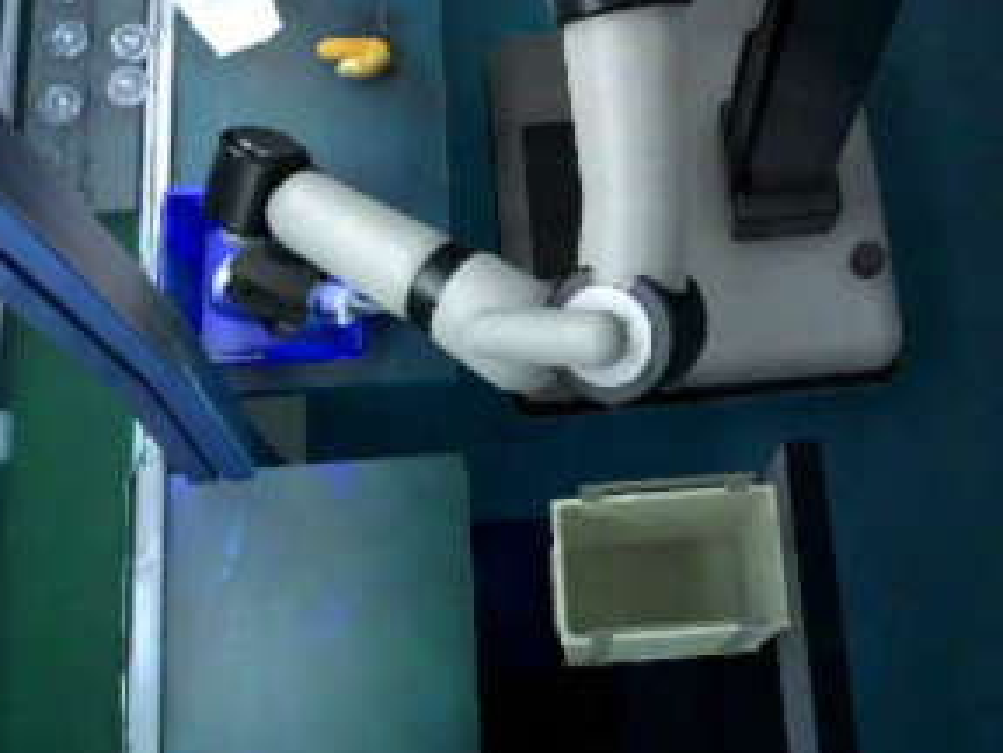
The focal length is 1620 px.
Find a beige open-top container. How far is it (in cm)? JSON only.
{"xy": [694, 587], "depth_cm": 157.5}
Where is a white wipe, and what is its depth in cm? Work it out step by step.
Position in the image: (221, 22)
Edges: (188, 20), (281, 24)
Size in the image = √((281 − 188)² + (24 − 20)²) = 93 px
Actual size ≈ 8.5 cm
Distance from the camera = focal length × actual size ÷ size in the image = 1620 × 8.5 ÷ 93 = 148.1 cm
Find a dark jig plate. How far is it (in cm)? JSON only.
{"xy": [99, 130], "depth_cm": 142.5}
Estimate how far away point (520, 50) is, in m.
2.063
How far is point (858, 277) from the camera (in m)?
1.962
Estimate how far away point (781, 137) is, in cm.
173.2
